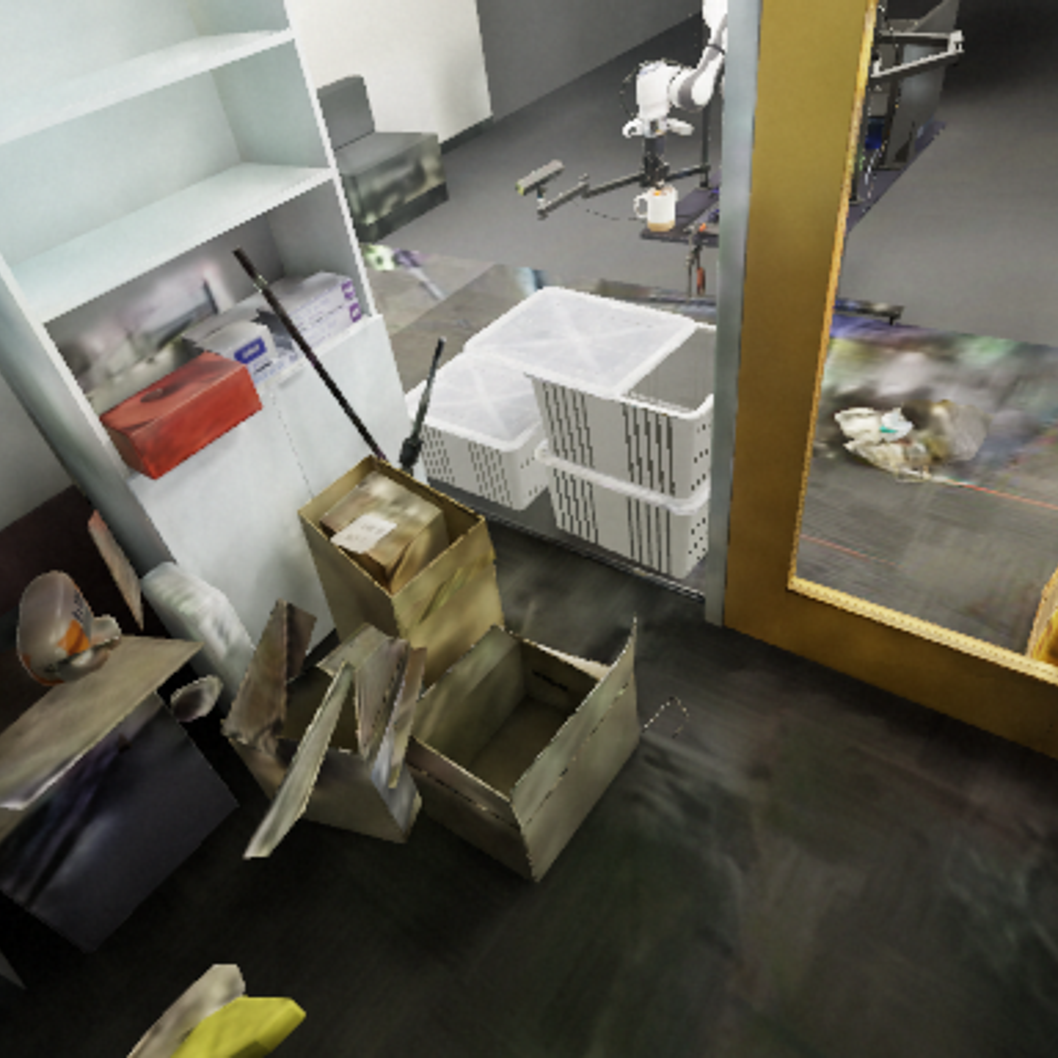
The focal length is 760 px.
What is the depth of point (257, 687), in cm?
168.6
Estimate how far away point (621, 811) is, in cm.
183.0
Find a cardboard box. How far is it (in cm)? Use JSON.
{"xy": [433, 621], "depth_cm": 185.3}
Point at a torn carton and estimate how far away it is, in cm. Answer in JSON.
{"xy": [356, 761], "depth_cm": 163.2}
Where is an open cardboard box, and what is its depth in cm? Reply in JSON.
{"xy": [494, 761], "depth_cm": 198.5}
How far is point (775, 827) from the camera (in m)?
1.737
